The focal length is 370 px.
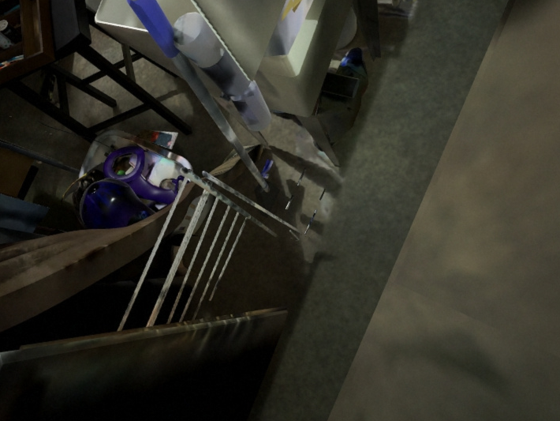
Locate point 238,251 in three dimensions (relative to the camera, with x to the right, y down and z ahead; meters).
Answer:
(-0.186, 0.185, 1.660)

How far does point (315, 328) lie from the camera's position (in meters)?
1.498

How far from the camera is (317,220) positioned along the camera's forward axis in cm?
157.9

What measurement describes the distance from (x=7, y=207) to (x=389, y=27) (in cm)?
170.6

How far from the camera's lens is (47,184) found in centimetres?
206.9

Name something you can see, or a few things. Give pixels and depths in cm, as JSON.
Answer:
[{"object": "purple plastic ring", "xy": [143, 186], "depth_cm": 146.9}, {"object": "black stool", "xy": [62, 6], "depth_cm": 127.7}]

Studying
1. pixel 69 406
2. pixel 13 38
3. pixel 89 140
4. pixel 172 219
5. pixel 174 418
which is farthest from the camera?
pixel 89 140

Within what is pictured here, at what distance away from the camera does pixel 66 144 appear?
6.836ft

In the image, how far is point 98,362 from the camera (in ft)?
1.750

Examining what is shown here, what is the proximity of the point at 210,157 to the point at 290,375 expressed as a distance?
3.435 feet

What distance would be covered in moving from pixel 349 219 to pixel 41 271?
1.105 metres

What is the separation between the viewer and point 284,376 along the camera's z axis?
149.8cm

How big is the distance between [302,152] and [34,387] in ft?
4.469

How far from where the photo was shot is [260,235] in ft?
5.390

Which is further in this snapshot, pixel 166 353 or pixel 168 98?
pixel 168 98

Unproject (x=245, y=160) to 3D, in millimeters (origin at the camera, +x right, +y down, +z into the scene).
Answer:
(-97, -141, 1047)

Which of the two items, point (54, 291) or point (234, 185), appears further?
point (234, 185)

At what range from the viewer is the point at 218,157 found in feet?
5.847
